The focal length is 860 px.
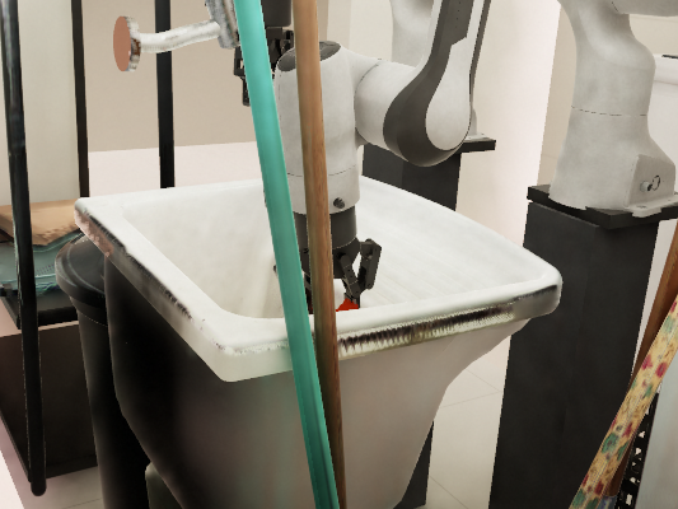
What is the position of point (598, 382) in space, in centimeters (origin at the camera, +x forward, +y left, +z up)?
(135.3, -40.9, -20.2)

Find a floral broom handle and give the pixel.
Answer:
(622, 430)

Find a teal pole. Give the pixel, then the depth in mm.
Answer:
(283, 251), 789 mm

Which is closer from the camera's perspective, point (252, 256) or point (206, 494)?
point (206, 494)

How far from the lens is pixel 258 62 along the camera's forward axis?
29.74 inches

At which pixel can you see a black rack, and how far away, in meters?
(50, 424), 2.067 meters

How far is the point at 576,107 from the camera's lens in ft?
4.133

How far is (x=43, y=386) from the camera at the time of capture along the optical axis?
2242 mm

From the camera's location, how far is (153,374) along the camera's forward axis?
3.322 ft

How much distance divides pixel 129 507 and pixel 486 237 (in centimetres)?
91.8

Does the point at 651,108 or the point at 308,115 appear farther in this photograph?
the point at 651,108

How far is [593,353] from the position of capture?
1323 millimetres

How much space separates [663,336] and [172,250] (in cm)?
69.8

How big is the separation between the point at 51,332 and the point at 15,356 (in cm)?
17.5

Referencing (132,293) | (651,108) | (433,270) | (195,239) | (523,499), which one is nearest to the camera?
(132,293)

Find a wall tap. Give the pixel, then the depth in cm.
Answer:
(126, 32), 89.9 cm

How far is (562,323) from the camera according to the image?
1315 mm

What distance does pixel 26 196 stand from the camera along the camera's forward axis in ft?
5.463

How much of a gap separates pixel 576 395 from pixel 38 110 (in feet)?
5.739

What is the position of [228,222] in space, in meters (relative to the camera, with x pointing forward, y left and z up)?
(1.301, 0.168, 0.049)

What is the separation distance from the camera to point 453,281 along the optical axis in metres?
1.142
